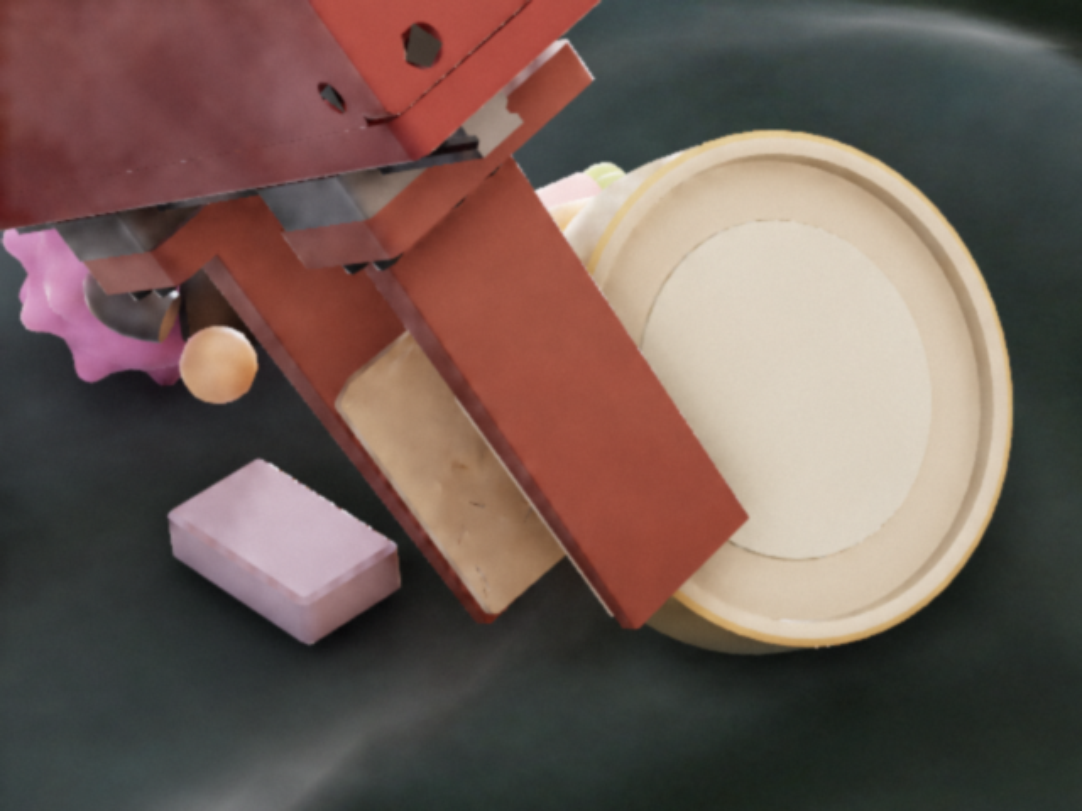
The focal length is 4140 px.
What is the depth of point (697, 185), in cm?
57.9
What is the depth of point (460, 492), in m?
0.58
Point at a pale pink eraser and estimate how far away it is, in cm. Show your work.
Pixel: (232, 521)
Endpoints: (247, 606), (321, 495)
Apparent span = √((321 - 247)² + (606 - 495)²) = 133 px
Physical span ≈ 2.1 cm
Depth = focal length · physical span / apparent span = 4140 · 2.1 / 133 = 65.4 cm
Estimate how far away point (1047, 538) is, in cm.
61.4
